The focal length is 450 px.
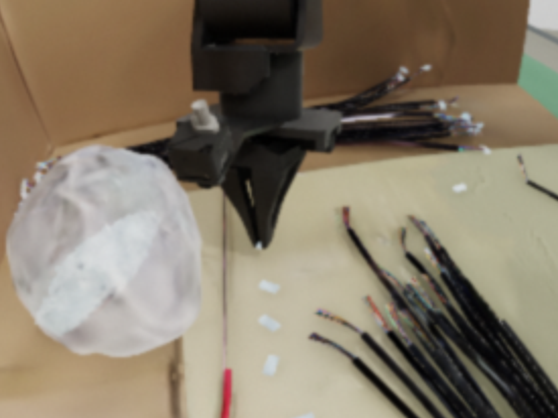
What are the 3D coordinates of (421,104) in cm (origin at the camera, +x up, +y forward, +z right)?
(13.7, 56.1, 18.4)

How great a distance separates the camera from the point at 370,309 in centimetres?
30.0

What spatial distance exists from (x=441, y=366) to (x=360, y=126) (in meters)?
0.311

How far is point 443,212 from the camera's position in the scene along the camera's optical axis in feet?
1.269

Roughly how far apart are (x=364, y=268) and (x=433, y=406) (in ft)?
0.413

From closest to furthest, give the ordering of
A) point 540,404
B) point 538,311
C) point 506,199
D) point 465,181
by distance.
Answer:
point 540,404 → point 538,311 → point 506,199 → point 465,181

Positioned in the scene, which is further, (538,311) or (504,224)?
(504,224)

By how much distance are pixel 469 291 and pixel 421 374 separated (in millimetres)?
81

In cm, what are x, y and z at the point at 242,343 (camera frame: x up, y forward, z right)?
(-8.8, 28.7, -2.4)

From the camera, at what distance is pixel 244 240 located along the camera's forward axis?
0.372 meters

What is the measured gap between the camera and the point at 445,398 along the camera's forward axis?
237mm

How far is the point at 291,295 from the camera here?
1.050 ft

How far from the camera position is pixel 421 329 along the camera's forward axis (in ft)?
0.901

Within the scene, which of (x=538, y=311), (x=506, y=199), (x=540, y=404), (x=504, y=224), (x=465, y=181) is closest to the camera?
(x=540, y=404)

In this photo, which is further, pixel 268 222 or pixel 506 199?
pixel 506 199

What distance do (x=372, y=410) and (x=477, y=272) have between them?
0.146 meters

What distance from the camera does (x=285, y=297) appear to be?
319mm

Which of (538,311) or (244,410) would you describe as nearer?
(244,410)

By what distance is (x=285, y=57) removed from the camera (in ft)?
0.887

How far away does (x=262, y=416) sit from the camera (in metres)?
0.243

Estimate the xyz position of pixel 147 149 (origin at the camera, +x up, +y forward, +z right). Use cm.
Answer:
(6.8, 48.6, -14.5)

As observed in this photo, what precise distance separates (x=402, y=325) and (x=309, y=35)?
0.196 metres
